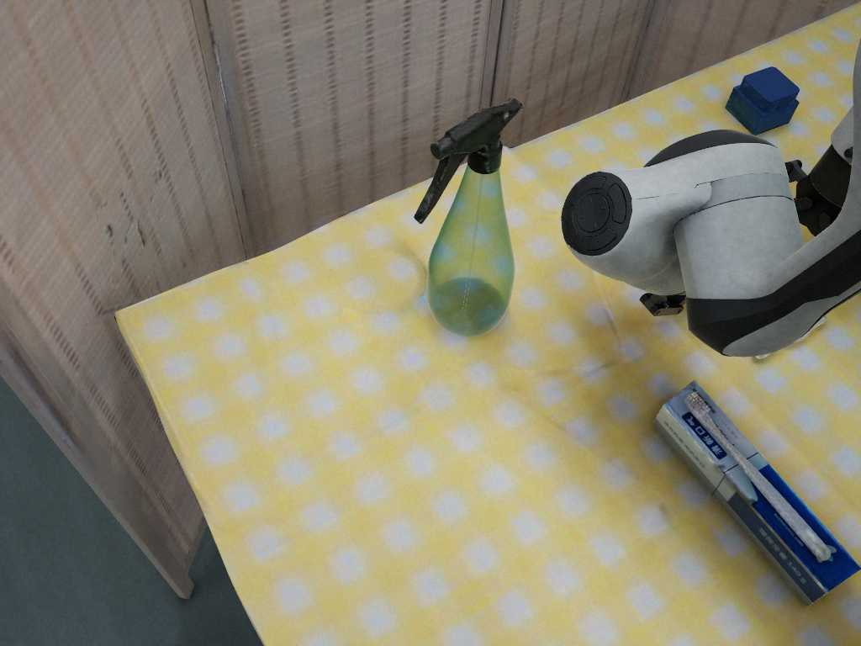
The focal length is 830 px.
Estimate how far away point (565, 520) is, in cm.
81.3
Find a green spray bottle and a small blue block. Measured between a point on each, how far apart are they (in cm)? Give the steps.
Green spray bottle: pixel (480, 274), depth ~ 84.0 cm
Small blue block: pixel (776, 93), depth ~ 111.0 cm
Offset across the image ~ 48.7 cm
Depth offset = 111.0 - 84.0 = 27.0 cm
Straight-line distance = sqrt(offset across the image**2 + depth offset**2) = sqrt(48.7**2 + 27.0**2) = 55.7 cm
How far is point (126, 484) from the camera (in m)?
1.15
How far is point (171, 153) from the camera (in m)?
1.07
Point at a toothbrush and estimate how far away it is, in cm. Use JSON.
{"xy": [696, 405], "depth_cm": 82.7}
